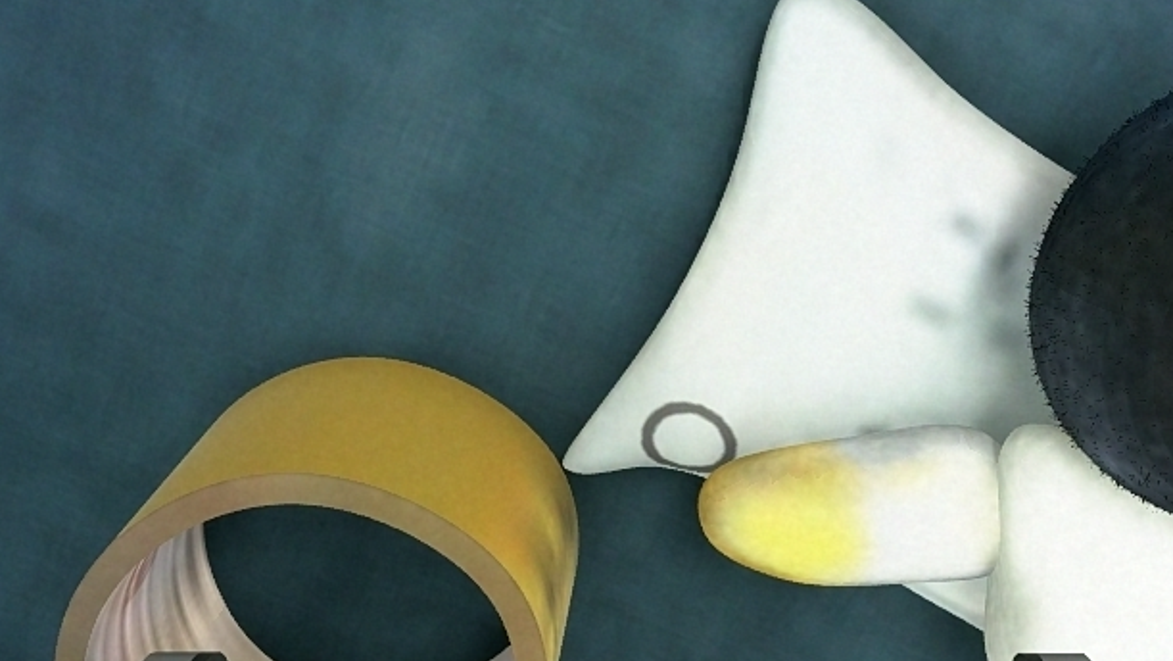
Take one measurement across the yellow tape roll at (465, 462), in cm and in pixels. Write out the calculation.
Real span ≈ 8.6 cm
Opposite edges: (105, 551), (577, 551)
Apparent span = 577 - 105 = 472 px
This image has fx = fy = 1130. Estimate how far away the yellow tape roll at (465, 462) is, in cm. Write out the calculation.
Distance = focal length × real span / apparent span = 1130 × 8.6 / 472 = 20.6 cm
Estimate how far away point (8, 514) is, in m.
0.254
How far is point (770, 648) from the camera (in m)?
0.263
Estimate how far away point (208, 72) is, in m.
0.228
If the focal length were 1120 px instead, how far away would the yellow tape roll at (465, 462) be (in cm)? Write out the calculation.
Distance = focal length × real span / apparent span = 1120 × 8.6 / 472 = 20.4 cm
